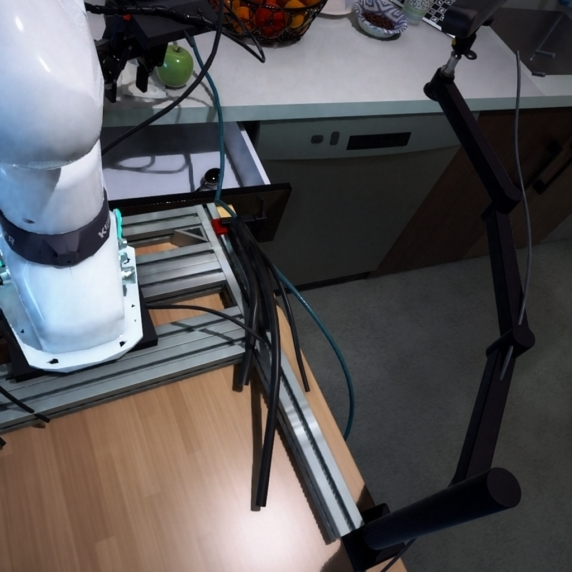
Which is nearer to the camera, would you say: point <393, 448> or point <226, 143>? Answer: point <226, 143>
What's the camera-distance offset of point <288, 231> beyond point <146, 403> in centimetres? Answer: 77.3 cm
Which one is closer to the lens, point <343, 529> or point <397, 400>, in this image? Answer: point <343, 529>
